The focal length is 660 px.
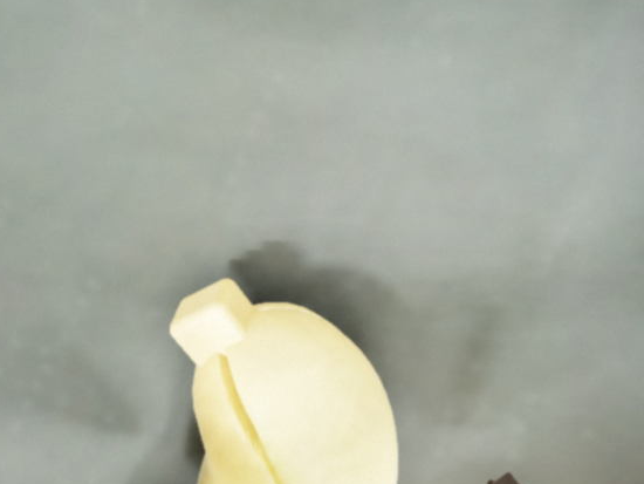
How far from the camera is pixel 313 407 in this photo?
99 mm

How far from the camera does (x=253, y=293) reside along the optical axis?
124mm

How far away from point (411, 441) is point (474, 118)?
7.3 centimetres

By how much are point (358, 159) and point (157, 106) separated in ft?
0.11

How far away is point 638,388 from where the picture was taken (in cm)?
13.8

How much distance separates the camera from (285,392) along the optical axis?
0.10 metres

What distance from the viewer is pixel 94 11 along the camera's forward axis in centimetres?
9.7

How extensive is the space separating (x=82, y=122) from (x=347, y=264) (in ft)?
0.17

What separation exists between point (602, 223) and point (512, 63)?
0.114 ft

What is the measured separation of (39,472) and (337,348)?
0.280 ft

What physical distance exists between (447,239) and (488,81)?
2.9cm

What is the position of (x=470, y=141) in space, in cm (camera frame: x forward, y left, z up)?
(10.9, -2.4, 1.6)

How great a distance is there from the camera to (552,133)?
0.11m

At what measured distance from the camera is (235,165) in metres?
0.11

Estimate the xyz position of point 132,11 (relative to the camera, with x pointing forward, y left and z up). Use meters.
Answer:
(0.097, 0.028, 0.034)

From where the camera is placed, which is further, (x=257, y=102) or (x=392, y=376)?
(x=392, y=376)

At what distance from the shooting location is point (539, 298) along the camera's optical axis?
12.6cm

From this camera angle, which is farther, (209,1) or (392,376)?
(392,376)

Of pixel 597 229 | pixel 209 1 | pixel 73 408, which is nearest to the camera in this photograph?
pixel 209 1

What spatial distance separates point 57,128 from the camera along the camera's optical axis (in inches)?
4.18

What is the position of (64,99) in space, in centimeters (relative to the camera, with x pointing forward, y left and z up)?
(10.4, 4.1, 2.3)

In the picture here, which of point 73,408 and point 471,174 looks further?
point 73,408

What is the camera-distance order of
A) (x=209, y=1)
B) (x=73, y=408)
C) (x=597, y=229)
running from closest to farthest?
1. (x=209, y=1)
2. (x=597, y=229)
3. (x=73, y=408)
